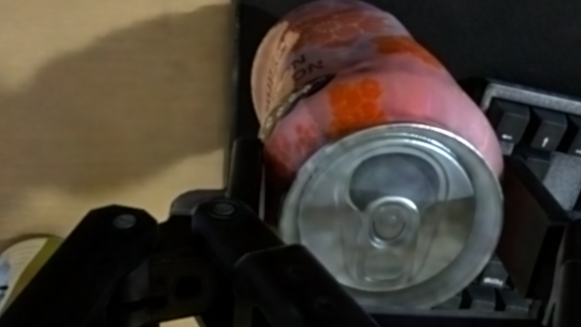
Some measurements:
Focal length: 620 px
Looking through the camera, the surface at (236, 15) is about 29.6 centimetres away.
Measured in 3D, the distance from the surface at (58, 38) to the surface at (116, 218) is 21.8 centimetres.
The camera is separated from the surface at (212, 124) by 32.5 centimetres.
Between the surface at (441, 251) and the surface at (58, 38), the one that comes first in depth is the surface at (441, 251).
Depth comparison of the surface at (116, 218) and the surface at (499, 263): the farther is the surface at (499, 263).
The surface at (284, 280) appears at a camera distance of 9.4 centimetres.
